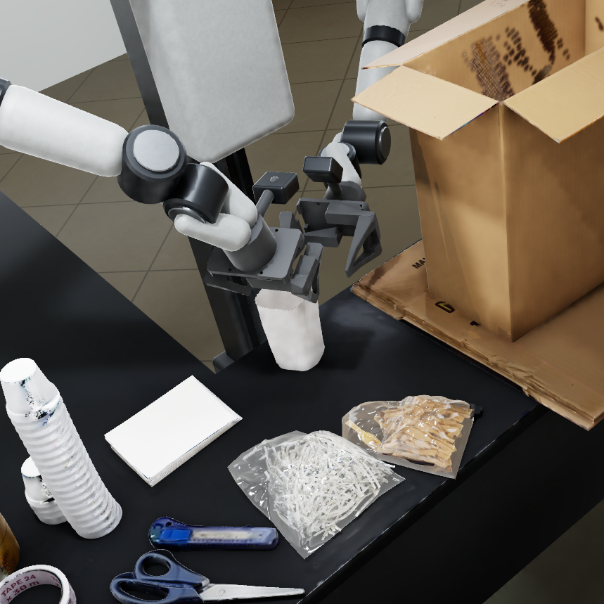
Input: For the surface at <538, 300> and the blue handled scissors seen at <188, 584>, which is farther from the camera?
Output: The surface at <538, 300>.
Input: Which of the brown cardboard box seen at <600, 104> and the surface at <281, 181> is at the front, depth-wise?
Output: The brown cardboard box seen at <600, 104>.
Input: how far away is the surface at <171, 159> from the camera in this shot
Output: 89.5 cm.
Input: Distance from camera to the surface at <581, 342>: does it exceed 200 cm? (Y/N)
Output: N.
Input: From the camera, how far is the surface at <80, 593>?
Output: 93.5 cm.
